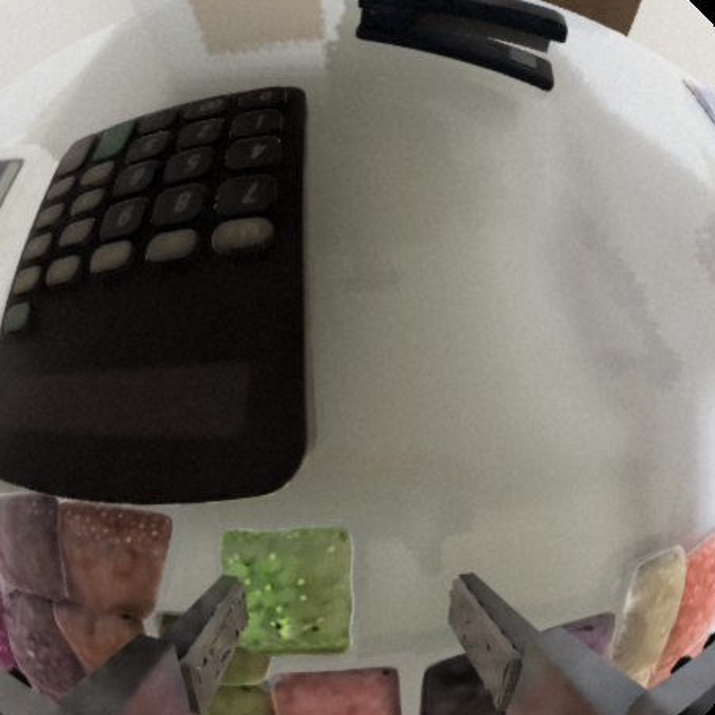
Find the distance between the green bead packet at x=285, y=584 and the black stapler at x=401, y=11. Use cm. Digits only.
24.2
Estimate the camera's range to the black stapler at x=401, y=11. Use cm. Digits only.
11.2
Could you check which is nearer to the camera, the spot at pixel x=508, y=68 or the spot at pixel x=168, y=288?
spot at pixel x=168, y=288
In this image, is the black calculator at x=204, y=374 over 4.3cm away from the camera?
Yes.
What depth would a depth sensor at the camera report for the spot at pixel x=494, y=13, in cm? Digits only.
9.8
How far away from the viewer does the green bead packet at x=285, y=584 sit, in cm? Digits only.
7.9
